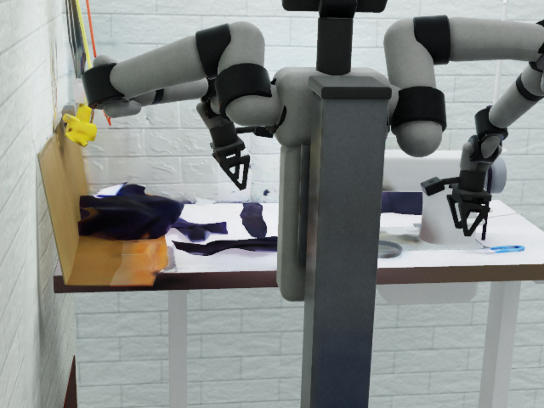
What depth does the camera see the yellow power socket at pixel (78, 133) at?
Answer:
1.92 meters
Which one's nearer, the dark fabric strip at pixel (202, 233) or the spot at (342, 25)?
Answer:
The spot at (342, 25)
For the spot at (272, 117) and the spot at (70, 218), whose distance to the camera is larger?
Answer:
The spot at (70, 218)
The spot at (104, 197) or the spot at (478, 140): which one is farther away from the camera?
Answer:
The spot at (104, 197)
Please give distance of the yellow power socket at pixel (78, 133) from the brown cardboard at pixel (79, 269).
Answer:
0.31 meters
